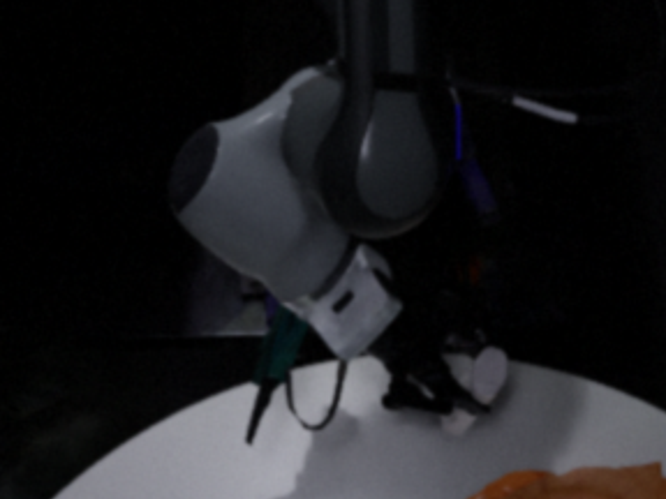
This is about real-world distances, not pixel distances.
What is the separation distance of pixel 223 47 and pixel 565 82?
0.416m

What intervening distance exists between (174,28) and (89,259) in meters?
0.348

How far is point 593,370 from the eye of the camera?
8.471ft

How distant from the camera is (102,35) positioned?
5.814 feet

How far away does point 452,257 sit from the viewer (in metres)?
1.556

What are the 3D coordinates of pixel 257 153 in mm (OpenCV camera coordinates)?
(-55, -71, 1075)

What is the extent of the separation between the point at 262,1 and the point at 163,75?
15.9 cm

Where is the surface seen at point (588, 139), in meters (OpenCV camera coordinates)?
(0.301, -0.130, 1.664)

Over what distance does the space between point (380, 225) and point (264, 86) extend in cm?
71.8

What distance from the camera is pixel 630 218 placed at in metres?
2.782

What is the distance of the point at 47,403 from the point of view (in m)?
2.585

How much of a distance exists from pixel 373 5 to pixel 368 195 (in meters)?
0.129

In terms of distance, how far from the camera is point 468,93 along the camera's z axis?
169.1 cm

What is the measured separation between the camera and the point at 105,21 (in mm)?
1785

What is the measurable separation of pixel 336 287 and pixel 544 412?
0.339 meters

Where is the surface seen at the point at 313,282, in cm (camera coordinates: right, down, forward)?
(-1.5, 2.6, 110.6)

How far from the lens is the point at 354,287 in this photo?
1.101 metres

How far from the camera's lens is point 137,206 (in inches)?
63.89
